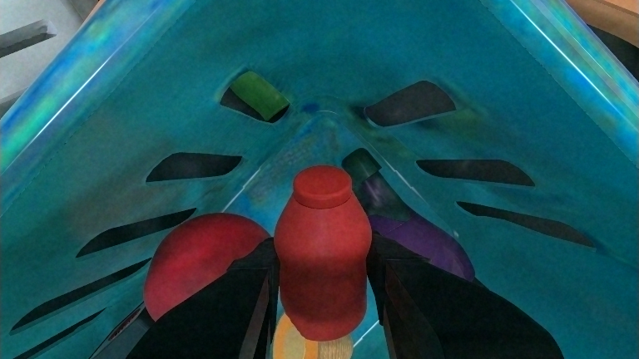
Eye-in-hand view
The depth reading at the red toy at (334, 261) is 125 mm.
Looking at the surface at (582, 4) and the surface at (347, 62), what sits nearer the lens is the surface at (582, 4).
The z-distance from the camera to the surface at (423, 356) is 86 mm.
